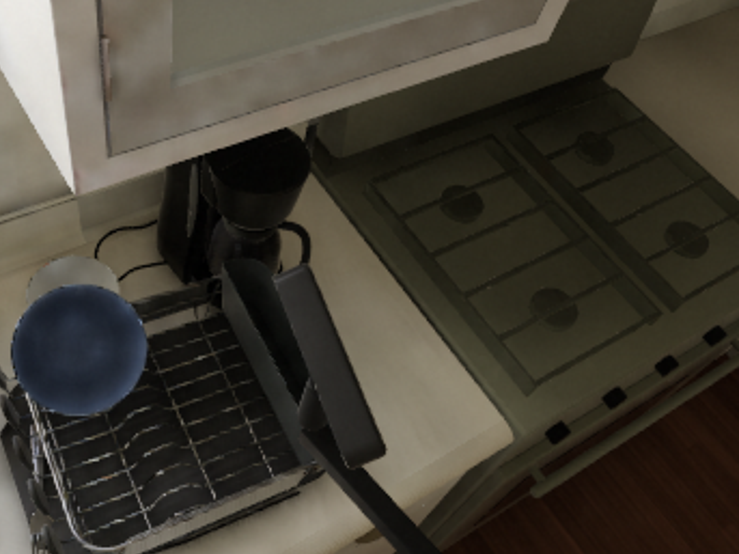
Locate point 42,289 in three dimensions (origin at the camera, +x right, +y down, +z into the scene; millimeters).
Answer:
(-506, 20, 1134)

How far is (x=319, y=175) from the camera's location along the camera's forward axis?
1422 mm

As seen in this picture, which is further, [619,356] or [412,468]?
[619,356]

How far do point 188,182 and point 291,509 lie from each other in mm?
482

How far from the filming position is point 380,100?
1.301 meters

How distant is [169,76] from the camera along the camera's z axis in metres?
0.650

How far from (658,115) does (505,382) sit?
33.62 inches

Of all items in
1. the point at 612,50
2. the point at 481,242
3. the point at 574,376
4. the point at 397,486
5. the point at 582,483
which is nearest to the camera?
the point at 397,486

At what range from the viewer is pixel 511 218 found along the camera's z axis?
1407 millimetres

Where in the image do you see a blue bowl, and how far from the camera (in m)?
(91,328), 1.005 m

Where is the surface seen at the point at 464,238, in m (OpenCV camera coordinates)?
(0.162, -0.067, 1.353)

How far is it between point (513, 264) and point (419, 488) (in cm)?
47.2

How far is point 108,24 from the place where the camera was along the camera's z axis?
22.58 inches

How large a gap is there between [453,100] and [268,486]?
0.811m

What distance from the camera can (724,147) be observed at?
1.751 metres

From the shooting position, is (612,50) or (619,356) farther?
(612,50)

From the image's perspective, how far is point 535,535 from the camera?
2088 millimetres

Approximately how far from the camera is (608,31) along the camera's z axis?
158.9 centimetres
